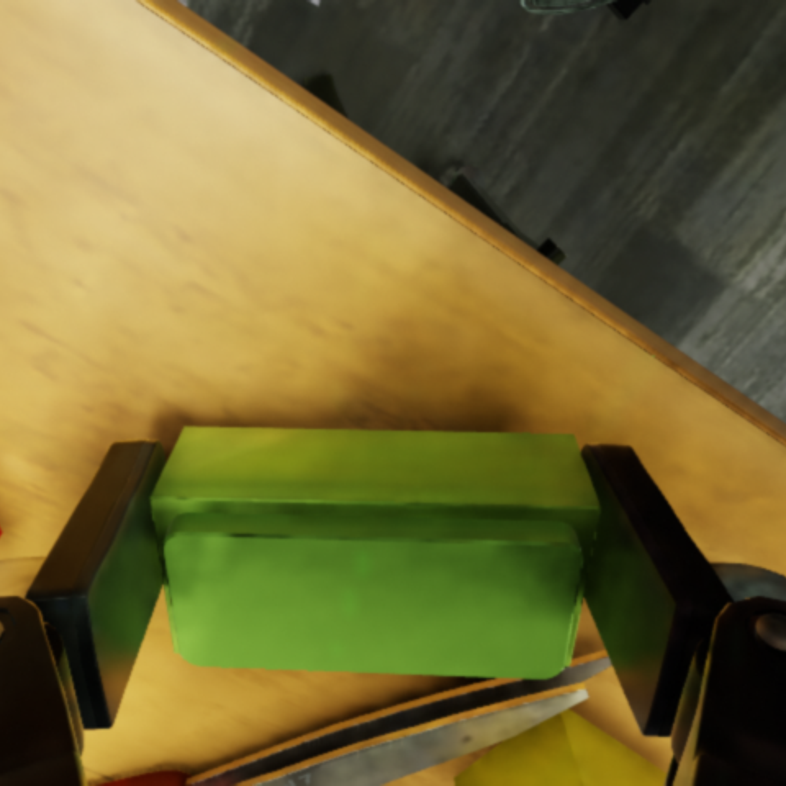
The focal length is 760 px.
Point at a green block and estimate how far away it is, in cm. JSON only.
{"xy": [252, 511], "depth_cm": 10.9}
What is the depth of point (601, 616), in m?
0.11
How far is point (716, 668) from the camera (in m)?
0.07
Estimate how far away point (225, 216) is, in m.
0.11
